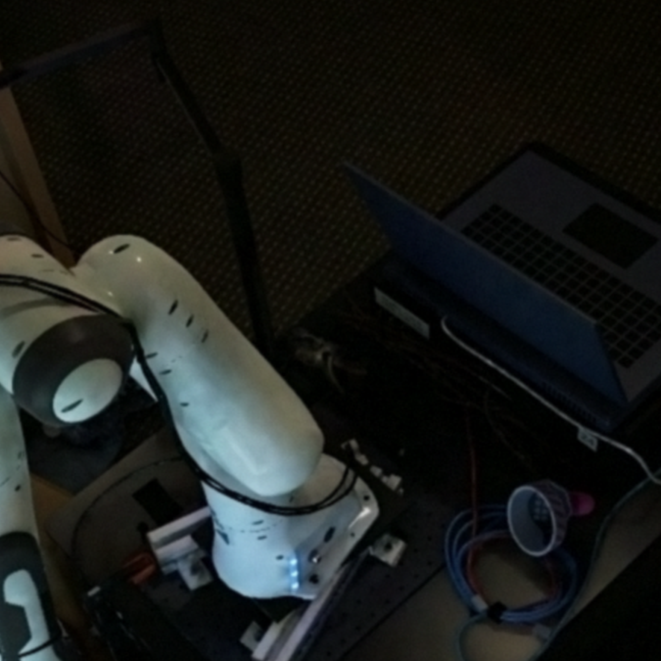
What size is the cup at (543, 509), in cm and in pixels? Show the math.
Actual size ≈ 9.3 cm
Opposite edges: (515, 540), (565, 488)
Size in pixels = √((565 − 515)² + (540 − 488)²) = 72 px
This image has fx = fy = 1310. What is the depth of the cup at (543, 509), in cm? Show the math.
Distance = focal length × actual size ÷ size in pixels = 1310 × 9.3 ÷ 72 = 169.2 cm
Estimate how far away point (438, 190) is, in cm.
303.5
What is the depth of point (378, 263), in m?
2.026
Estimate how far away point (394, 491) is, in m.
1.689
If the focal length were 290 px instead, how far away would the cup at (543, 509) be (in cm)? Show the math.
Distance = focal length × actual size ÷ size in pixels = 290 × 9.3 ÷ 72 = 37.5 cm
